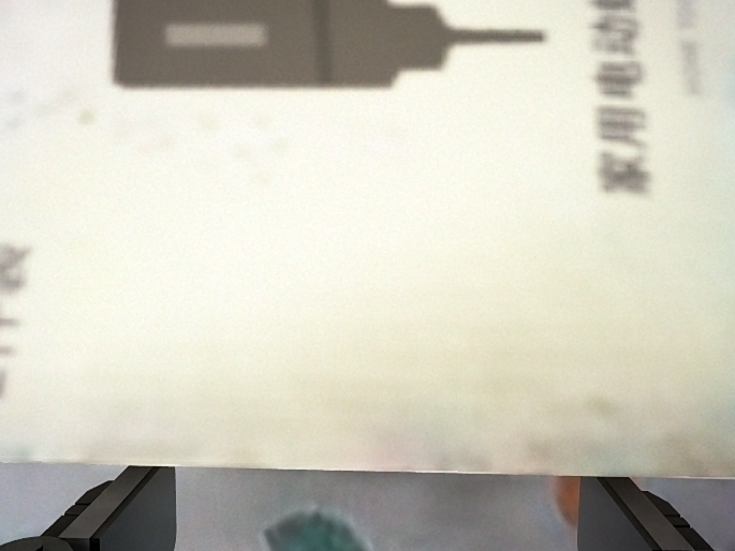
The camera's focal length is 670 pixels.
[request] is pixel (444,467) further away than 9 cm from cam
[reply] Yep.
[request] Say whether pixel (626,226) is located less than 27 cm from the camera that shot this.
[reply] Yep.
[request] Which of pixel (283,501) and pixel (699,115) is at the front, depth-wise?
[reply] Pixel (699,115).
[request] Pixel (344,32) — depth?
[reply] About 13.4 cm.
[request] Could you estimate how far pixel (501,356) is from the camera?
[reply] About 11.6 cm.
[request] Does pixel (367,255) fall at a range of less than 8 cm from the camera?
[reply] Nope.
